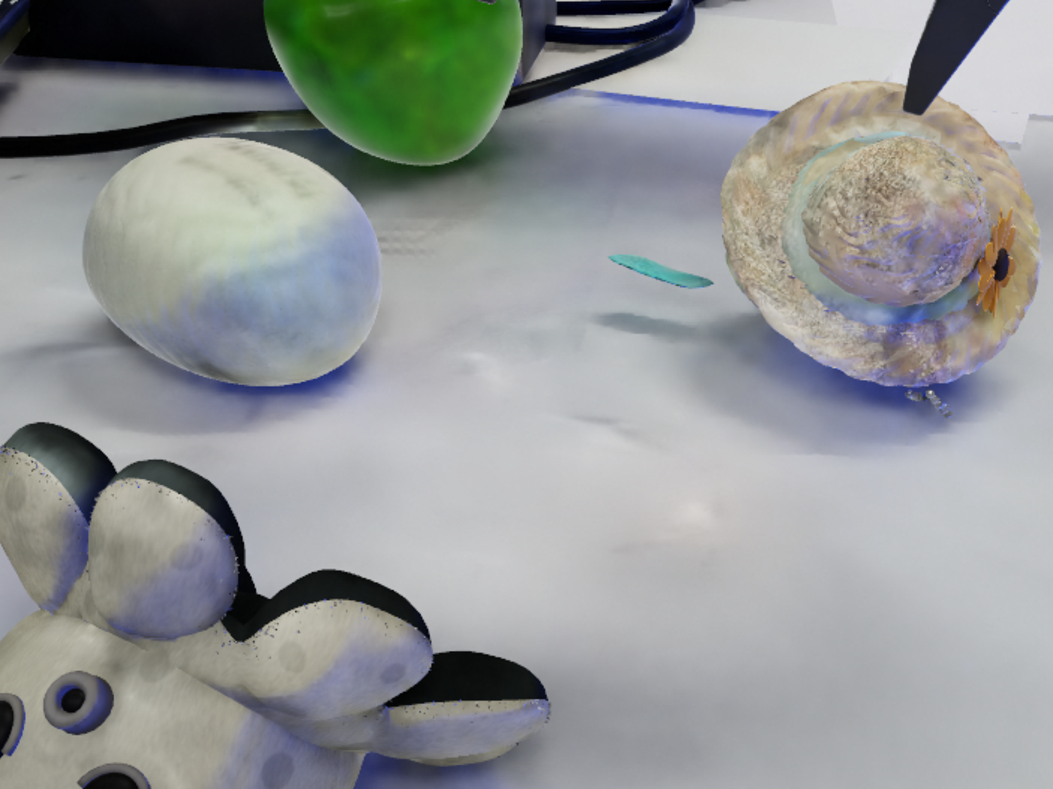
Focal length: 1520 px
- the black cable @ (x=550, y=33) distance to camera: 56.8 centimetres.
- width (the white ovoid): 7.1 centimetres.
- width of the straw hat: 7.8 centimetres.
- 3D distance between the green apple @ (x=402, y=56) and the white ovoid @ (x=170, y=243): 12.0 centimetres.
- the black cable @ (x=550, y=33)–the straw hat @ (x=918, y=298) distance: 25.9 centimetres.
